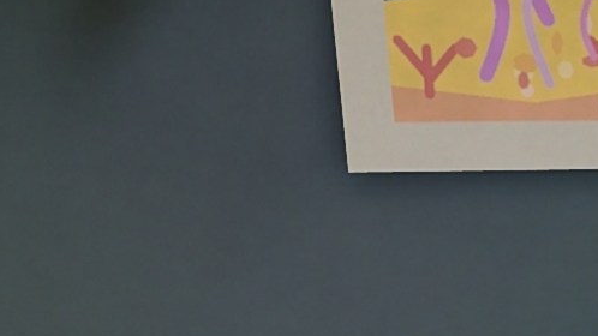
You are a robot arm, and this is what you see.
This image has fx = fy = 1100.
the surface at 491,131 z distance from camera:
13 cm.
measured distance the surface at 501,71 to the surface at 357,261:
3 cm.
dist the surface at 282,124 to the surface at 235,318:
3 cm.
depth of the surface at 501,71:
13 cm.
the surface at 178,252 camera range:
15 cm.
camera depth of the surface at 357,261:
14 cm.
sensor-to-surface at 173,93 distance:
14 cm.
